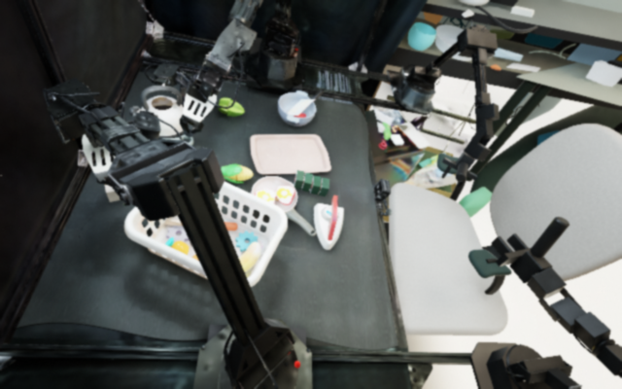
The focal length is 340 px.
Q1. What's the distance from my viewpoint to the pink rectangular tray @ x=286, y=150?
(1) 10 cm (2) 47 cm (3) 99 cm (4) 22 cm
A1. 3

Q2. Measure longest side of the pink rectangular tray @ x=286, y=150.
(1) 23 cm (2) 34 cm (3) 15 cm (4) 51 cm
A2. 1

